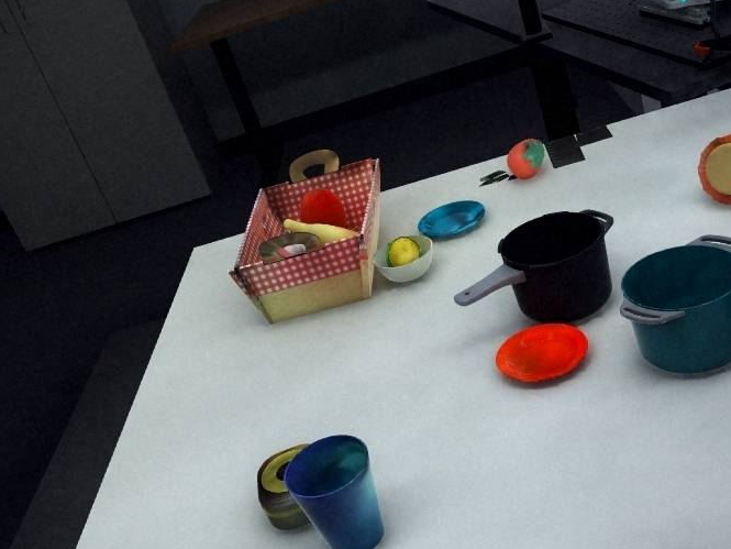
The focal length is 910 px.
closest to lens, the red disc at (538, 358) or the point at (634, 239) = The red disc at (538, 358).
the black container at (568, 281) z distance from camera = 955 mm.
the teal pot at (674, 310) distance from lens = 816 mm.
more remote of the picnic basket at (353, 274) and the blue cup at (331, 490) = The picnic basket.
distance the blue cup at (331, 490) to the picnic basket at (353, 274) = 389 mm.
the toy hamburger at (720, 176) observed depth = 1085 mm.
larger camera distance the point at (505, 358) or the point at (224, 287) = The point at (224, 287).
